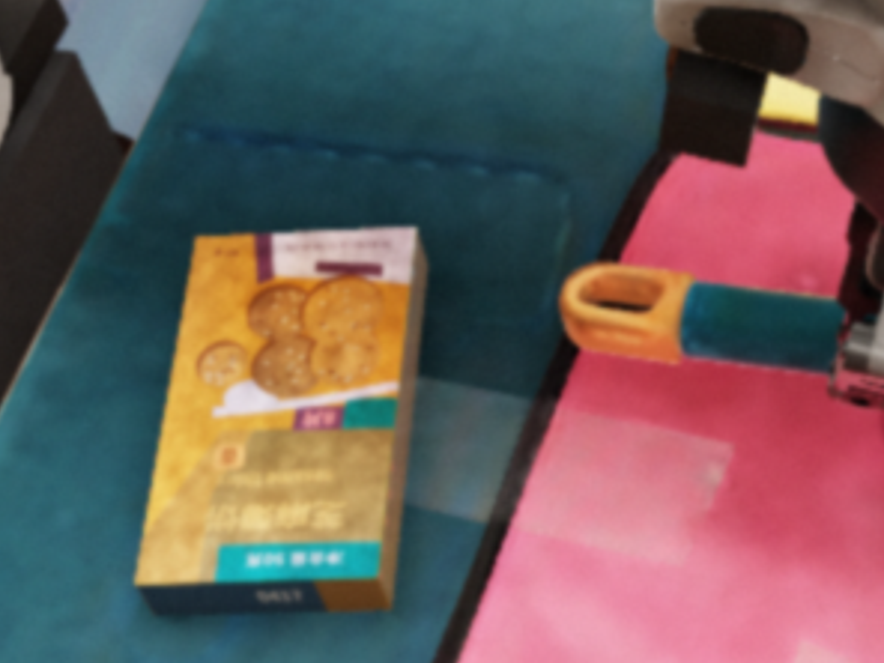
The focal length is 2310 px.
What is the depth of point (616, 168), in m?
0.903
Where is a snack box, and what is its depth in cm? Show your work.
Pixel: (264, 497)
Edges: (164, 409), (409, 435)
Apparent size = √((409 - 164)² + (435 - 409)²) = 246 px
True size ≈ 8.9 cm
Distance from the camera = focal length · true size / apparent size = 2310 · 8.9 / 246 = 83.6 cm
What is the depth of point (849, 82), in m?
0.608
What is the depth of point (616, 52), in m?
0.938
